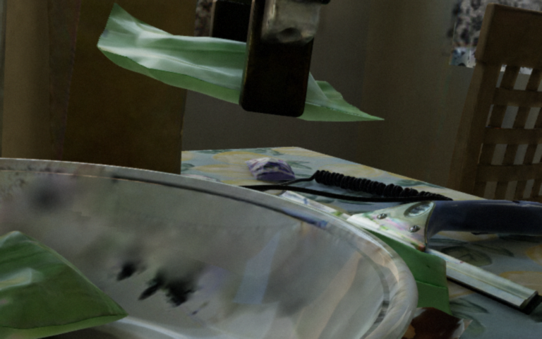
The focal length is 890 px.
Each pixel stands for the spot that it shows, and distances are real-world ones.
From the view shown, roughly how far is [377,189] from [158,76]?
545mm

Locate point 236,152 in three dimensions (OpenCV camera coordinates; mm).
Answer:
(-40, -20, 1024)

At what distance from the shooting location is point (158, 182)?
1.636 feet

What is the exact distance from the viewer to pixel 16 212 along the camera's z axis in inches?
19.27

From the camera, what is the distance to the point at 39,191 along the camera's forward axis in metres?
0.497

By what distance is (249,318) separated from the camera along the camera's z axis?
16.52 inches

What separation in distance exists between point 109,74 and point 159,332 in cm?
28.9

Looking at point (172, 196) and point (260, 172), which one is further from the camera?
point (260, 172)

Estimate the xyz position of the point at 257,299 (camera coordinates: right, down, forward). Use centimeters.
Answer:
(-0.7, 6.3, 42.9)

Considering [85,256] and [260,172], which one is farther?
[260,172]

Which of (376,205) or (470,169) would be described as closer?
(376,205)

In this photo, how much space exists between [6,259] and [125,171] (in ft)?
0.367

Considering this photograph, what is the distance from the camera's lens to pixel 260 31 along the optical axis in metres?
0.291

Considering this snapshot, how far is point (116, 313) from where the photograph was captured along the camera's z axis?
1.336ft

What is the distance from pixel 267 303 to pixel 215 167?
0.504 meters

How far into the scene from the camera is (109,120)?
66.7 cm

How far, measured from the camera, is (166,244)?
0.479 meters

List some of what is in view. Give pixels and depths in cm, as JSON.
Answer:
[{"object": "chair", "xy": [514, 30], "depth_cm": 131.2}, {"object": "light green packet", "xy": [207, 67], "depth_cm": 32.0}, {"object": "black coiled cable", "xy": [410, 194], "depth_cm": 81.2}, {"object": "purple packet", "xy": [274, 168], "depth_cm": 87.3}]
